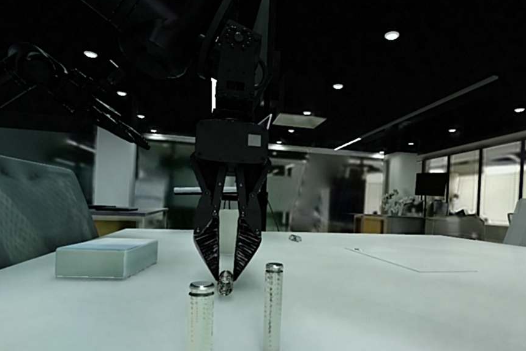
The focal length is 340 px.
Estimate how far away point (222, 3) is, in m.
0.384
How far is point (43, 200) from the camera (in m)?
0.643
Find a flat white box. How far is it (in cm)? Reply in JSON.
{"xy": [94, 264], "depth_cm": 39.1}
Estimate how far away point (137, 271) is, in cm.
43.4
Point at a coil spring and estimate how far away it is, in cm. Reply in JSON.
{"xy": [221, 277], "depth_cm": 34.1}
